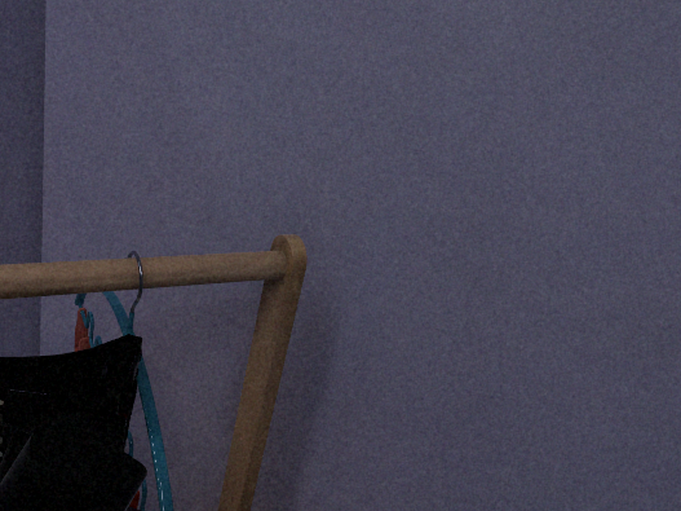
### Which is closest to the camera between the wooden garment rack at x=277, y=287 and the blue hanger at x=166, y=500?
the blue hanger

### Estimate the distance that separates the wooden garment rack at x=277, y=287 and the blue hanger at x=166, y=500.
~8.9 inches

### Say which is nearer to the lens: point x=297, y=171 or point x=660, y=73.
point x=660, y=73

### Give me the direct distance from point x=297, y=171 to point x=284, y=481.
~15.8 inches

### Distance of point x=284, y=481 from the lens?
~34.9 inches

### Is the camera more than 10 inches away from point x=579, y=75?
yep

